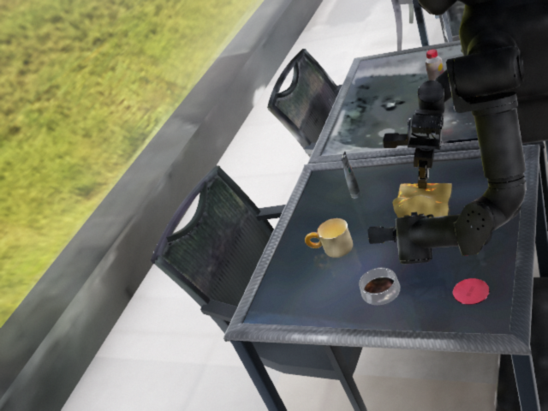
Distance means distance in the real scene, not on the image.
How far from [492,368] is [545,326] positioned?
287 mm

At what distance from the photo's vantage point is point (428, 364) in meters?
2.434

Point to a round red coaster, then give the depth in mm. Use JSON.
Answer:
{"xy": [479, 290], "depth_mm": 1691}

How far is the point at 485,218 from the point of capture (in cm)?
138.0

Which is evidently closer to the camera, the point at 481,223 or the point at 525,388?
the point at 481,223

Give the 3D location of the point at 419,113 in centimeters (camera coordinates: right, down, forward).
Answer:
(43.5, -27.6, 195.7)

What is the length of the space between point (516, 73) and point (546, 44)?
133mm

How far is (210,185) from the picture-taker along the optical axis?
2342 mm

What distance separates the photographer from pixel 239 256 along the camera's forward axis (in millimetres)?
2349

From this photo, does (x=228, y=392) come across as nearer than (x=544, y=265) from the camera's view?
No

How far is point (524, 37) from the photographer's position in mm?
1375

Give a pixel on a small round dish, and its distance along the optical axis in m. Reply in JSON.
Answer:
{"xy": [375, 285], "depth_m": 1.807}

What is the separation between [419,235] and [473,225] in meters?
0.194

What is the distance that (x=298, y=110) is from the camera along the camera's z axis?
9.128ft

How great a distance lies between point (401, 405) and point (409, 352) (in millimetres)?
238

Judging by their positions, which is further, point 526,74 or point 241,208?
point 241,208

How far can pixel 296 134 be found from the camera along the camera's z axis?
2.679 m

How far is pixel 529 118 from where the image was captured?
60.45 inches

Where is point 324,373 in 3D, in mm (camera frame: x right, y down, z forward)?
(161, 541, 2098)

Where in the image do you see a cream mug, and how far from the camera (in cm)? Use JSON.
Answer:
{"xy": [336, 244], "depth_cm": 193.8}
